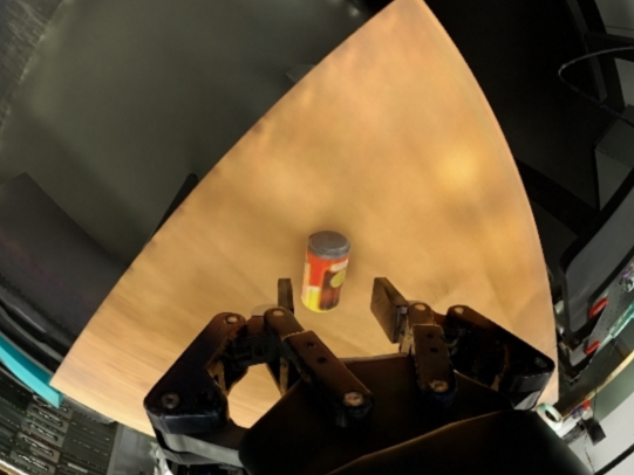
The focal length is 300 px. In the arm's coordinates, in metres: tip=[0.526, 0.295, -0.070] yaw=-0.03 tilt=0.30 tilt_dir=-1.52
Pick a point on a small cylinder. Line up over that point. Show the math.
Small cylinder: pixel (315, 286)
Where the gripper would land: (327, 277)
Gap right in the image ≈ -0.006 m
Gap up in the image ≈ -0.008 m
Image right, in the arm's axes = (cos(yaw), sin(yaw)) = (cos(-0.03), sin(-0.03)) = (1.000, -0.030)
Image up, in the arm's axes = (-sin(yaw), cos(yaw)) = (0.030, 1.000)
Move = gap right · image right + gap up · image up = -0.006 · (1.000, -0.030) + (-0.008) · (0.030, 1.000) = (-0.006, -0.008) m
New position = tip + move = (0.526, 0.295) + (-0.006, -0.008) = (0.520, 0.287) m
Distance to move = √((-0.006)² + (-0.008)²) = 0.010 m
Lined up already (within 0.02 m)? 0.010 < 0.02, so yes
